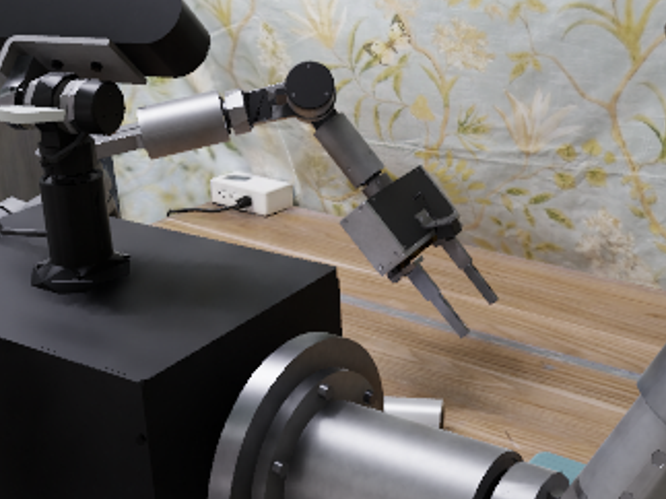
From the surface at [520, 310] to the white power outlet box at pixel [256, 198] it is 2 ft.
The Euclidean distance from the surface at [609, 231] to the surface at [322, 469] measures 3 ft.
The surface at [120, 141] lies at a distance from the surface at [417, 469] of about 2 ft.
